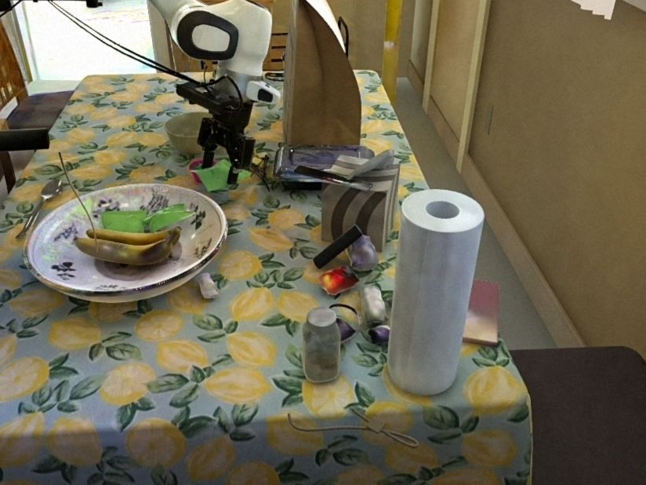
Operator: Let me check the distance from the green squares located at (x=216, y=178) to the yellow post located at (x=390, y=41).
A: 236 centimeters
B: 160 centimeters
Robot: B: 160 centimeters
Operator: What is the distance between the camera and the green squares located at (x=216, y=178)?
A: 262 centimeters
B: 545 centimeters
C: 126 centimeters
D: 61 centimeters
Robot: C: 126 centimeters
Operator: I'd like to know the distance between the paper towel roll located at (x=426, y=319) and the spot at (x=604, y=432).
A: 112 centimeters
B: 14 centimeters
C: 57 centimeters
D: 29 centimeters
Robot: C: 57 centimeters
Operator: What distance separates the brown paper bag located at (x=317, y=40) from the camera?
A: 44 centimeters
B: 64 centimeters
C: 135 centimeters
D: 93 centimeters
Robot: C: 135 centimeters
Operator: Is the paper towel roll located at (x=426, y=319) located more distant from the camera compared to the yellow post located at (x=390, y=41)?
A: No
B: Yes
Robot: A: No
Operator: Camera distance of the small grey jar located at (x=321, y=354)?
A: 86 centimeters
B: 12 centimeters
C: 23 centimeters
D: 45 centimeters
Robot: A: 86 centimeters
